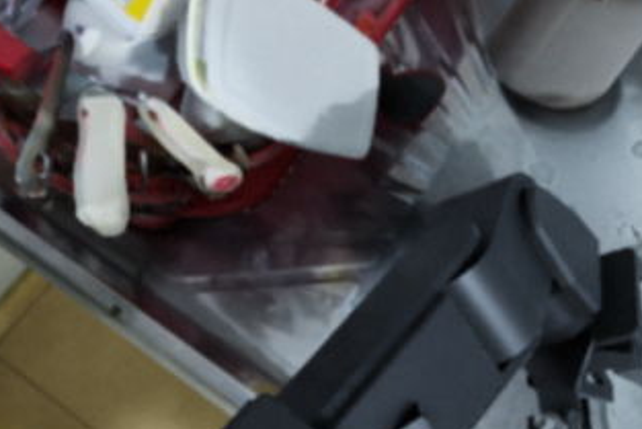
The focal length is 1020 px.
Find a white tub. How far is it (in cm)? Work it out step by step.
Location: (245, 15)
Edges: (178, 24), (377, 96)
Span in pixels = √((377 - 178)² + (96 - 24)²) = 212 px
True span ≈ 14.8 cm
Depth = focal length · true span / span in pixels = 1020 · 14.8 / 212 = 71.2 cm
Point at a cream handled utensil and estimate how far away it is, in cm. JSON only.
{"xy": [158, 122], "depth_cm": 70.9}
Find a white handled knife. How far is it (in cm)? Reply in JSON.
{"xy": [105, 107], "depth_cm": 71.2}
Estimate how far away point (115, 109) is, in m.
0.711
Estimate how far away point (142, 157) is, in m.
0.697
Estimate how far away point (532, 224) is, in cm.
57.3
